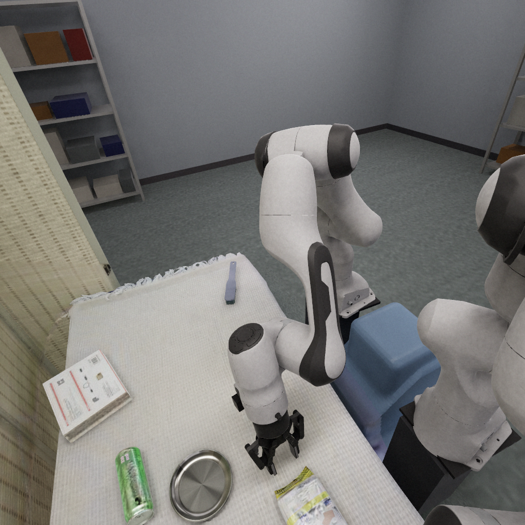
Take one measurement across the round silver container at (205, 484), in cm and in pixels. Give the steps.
Physical span ≈ 13.9 cm
Edge pixels: (174, 472), (228, 498)
Apparent span = √((228 − 174)² + (498 − 472)²) = 60 px
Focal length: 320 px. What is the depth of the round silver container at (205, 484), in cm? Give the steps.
Depth = focal length × physical span / apparent span = 320 × 13.9 / 60 = 74.1 cm
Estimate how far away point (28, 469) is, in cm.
94.3
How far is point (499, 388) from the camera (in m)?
0.29
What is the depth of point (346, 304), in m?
1.07
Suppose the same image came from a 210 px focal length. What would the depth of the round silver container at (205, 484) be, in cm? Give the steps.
Depth = focal length × physical span / apparent span = 210 × 13.9 / 60 = 48.6 cm
